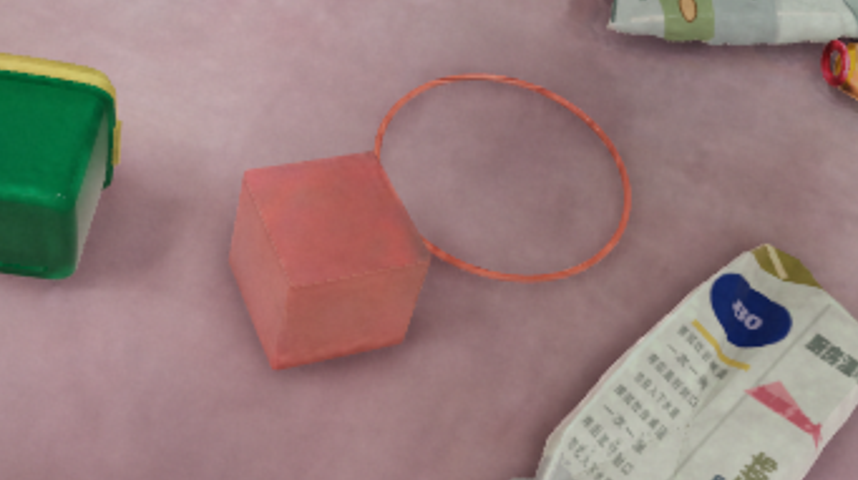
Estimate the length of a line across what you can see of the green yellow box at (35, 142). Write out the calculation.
Real size ≈ 10.4 cm
Opposite edges: (24, 276), (42, 58)
Size in the image = √((42 - 24)² + (276 - 58)²) = 219 px
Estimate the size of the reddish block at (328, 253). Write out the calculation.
Real size ≈ 9.5 cm
Opposite edges: (308, 161), (350, 354)
Size in the image = √((350 - 308)² + (354 - 161)²) = 198 px
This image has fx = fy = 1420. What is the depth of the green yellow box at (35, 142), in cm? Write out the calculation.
Depth = focal length · real size / size in the image = 1420 · 10.4 / 219 = 67.4 cm
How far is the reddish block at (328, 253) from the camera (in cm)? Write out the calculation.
Depth = focal length · real size / size in the image = 1420 · 9.5 / 198 = 68.1 cm
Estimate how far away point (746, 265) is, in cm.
73.6
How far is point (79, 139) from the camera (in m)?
0.630
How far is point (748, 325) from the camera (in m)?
0.721
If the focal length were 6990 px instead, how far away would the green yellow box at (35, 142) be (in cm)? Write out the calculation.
Depth = focal length · real size / size in the image = 6990 · 10.4 / 219 = 331.9 cm
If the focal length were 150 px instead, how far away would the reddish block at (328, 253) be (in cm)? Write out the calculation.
Depth = focal length · real size / size in the image = 150 · 9.5 / 198 = 7.2 cm
